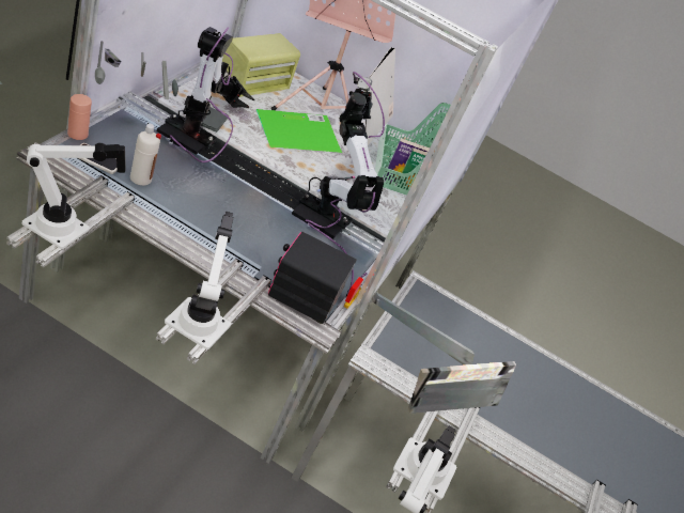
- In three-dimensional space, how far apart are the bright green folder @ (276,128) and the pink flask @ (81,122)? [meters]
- About 0.80 meters, straight-line.
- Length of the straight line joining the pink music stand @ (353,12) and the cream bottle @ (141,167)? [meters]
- Best guess: 1.05 meters.
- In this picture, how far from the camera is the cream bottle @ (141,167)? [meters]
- It's 2.74 meters away.
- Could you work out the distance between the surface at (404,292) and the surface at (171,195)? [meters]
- My estimate is 0.88 meters.
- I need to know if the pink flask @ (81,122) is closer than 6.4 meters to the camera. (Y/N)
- Y
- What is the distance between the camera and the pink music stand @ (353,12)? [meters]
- Approximately 3.15 meters.
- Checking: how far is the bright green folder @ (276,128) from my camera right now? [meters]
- The depth is 3.31 meters.
